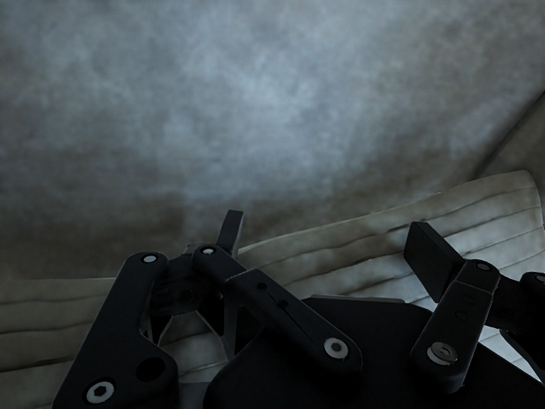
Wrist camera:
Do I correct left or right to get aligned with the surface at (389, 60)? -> Right
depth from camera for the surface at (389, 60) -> Approx. 16.6 centimeters
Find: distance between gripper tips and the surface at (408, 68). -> Approx. 9.8 centimeters
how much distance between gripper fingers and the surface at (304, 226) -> Approx. 8.1 centimeters
